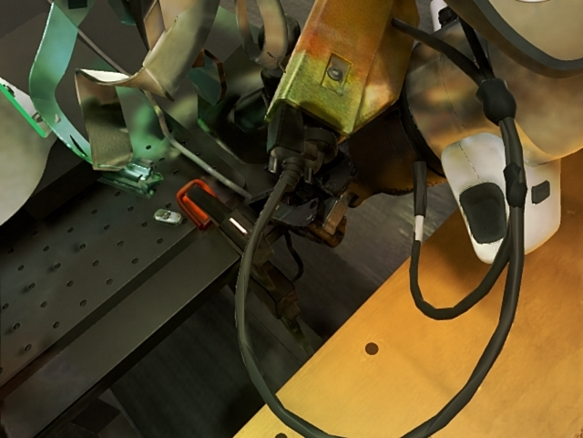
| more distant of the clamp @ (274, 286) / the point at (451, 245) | the clamp @ (274, 286) |
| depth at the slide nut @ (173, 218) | 44.3 cm |
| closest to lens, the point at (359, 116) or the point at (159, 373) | the point at (359, 116) |
